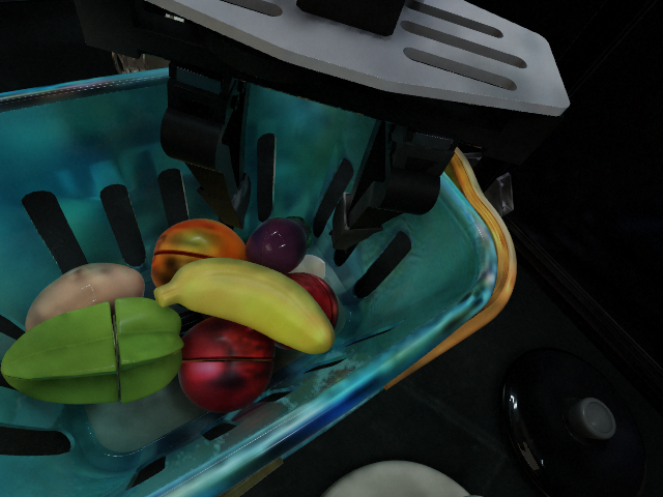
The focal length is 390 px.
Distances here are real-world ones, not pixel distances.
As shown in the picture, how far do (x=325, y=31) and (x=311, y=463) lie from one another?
232mm

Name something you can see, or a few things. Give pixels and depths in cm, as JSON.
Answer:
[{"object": "green toy food", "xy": [80, 363], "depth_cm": 17.7}, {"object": "red toy fruit", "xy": [234, 392], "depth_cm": 20.7}, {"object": "purple toy eggplant", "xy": [295, 235], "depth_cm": 24.8}, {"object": "orange toy fruit", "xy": [185, 233], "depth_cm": 23.3}, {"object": "green toy star fruit", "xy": [144, 321], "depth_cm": 19.8}, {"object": "yellow toy banana", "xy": [284, 321], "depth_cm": 20.2}]

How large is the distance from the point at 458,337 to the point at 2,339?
8.36 inches

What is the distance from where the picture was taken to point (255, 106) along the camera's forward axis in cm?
23.6

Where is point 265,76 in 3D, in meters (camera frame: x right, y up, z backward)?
(-0.019, 0.049, -0.113)

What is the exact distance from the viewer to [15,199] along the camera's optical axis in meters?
0.190

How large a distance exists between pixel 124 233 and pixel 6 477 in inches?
7.07

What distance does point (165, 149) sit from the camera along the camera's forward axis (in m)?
0.136

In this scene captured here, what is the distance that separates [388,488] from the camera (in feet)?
0.763

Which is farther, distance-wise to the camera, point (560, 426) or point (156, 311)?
point (560, 426)

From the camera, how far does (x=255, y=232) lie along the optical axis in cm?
24.7

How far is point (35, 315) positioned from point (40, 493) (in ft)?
0.310

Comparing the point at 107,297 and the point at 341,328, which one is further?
the point at 341,328

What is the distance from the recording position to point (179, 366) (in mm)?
210

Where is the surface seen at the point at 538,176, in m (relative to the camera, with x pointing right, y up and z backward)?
(0.183, 0.064, -0.350)

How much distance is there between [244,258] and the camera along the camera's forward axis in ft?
0.829

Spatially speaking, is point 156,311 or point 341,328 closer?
point 156,311

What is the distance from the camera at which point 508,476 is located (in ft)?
0.874
